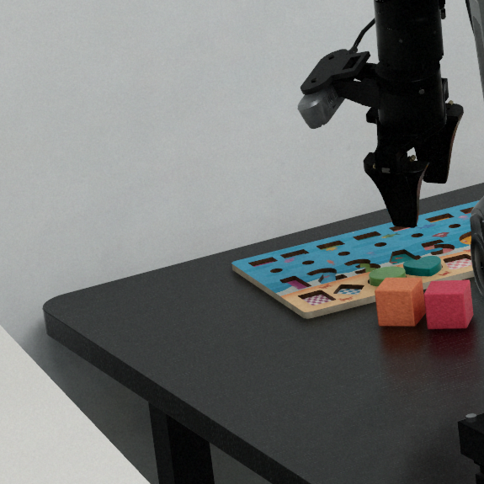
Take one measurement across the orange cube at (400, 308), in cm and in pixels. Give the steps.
True size: about 4.6 cm
Endpoints: (400, 277), (400, 326)
Size in pixels = 326 - 277 = 49 px
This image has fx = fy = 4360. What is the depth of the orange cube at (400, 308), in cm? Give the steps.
Depth = focal length * true size / size in pixels = 4360 * 4.6 / 49 = 409.3 cm
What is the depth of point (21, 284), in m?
4.110
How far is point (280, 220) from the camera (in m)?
4.218
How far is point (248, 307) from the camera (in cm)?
401.6
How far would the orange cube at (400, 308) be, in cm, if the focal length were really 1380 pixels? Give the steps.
Depth = focal length * true size / size in pixels = 1380 * 4.6 / 49 = 129.6 cm
